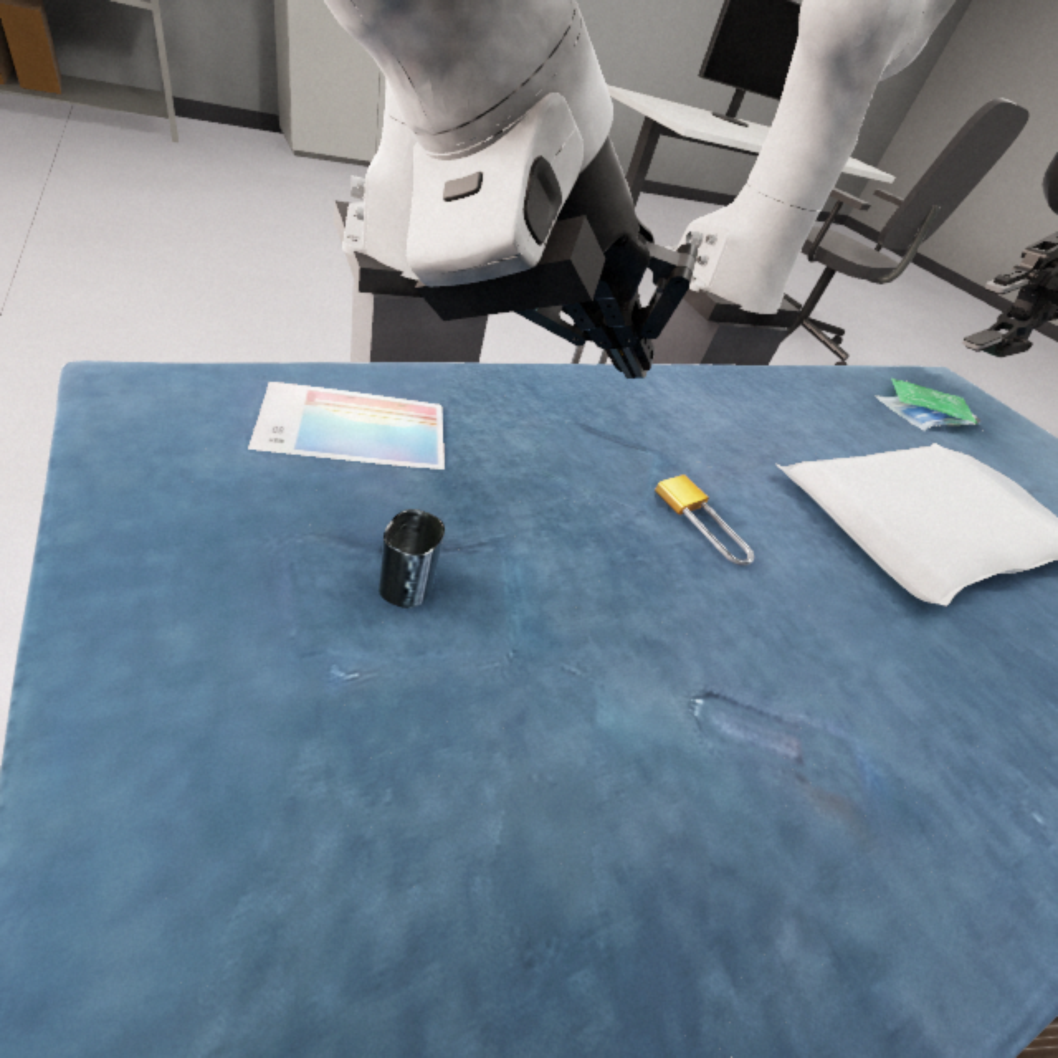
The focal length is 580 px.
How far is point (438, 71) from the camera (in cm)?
22.7
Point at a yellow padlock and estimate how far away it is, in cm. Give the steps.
Pixel: (683, 495)
Edges: (666, 479), (750, 563)
Size in the image = √((750 − 666)² + (563 − 479)²) = 119 px
True size ≈ 10.0 cm
Distance from the camera = focal length × true size / size in the image = 580 × 10.0 / 119 = 48.7 cm
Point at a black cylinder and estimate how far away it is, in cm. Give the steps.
Pixel: (402, 559)
Edges: (399, 606), (419, 509)
Size in the image = √((419 − 399)² + (606 − 509)²) = 99 px
True size ≈ 6.1 cm
Distance from the camera = focal length × true size / size in the image = 580 × 6.1 / 99 = 35.7 cm
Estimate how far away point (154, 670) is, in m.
0.296
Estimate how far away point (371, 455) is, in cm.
45.4
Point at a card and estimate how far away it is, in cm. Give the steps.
Pixel: (339, 427)
Edges: (259, 415), (442, 435)
Size in the image = √((442 − 259)² + (435 − 415)²) = 184 px
True size ≈ 14.4 cm
Distance from the camera = focal length × true size / size in the image = 580 × 14.4 / 184 = 45.4 cm
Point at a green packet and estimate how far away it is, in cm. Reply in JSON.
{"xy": [962, 410], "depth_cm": 78.0}
